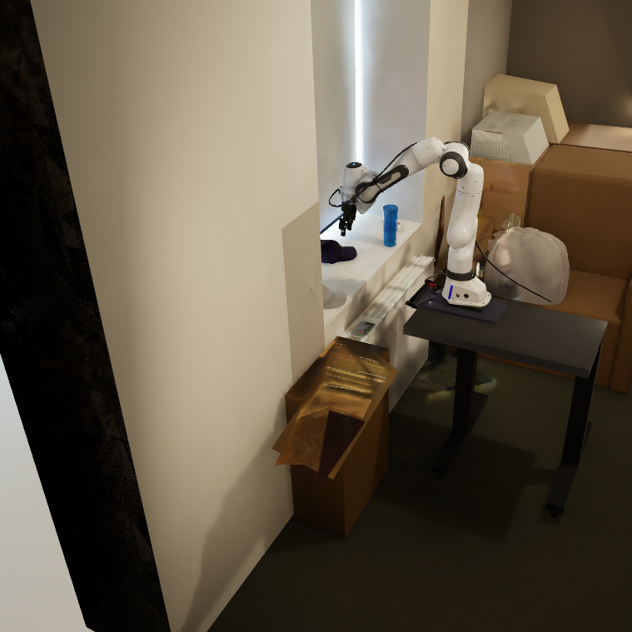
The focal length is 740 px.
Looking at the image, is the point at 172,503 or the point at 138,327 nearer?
the point at 138,327

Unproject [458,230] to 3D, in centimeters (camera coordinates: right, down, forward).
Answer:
(61.2, -36.9, 318.6)

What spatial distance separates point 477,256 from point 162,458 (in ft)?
8.39

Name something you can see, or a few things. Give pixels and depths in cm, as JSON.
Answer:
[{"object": "brown carton", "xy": [331, 500], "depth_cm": 326.9}, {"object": "light grey block", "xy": [516, 136], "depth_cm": 432.5}, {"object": "black cap", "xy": [329, 251], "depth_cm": 383.1}]

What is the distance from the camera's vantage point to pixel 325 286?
11.521 feet

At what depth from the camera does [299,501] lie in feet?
11.09

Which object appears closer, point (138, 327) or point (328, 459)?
point (138, 327)

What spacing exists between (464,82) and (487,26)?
0.46 m

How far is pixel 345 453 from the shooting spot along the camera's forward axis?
9.066 ft

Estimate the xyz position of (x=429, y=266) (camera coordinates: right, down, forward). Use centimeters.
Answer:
(63.3, -27.9, 414.5)

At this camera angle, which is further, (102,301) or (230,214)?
(230,214)

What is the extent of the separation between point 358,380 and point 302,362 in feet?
0.85

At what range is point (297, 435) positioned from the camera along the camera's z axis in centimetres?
286.1

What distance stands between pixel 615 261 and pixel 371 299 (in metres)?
1.60

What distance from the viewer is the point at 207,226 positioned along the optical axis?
7.797ft

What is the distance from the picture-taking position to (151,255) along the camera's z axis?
7.088ft

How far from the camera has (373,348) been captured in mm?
3355

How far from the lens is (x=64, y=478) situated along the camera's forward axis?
2760 mm
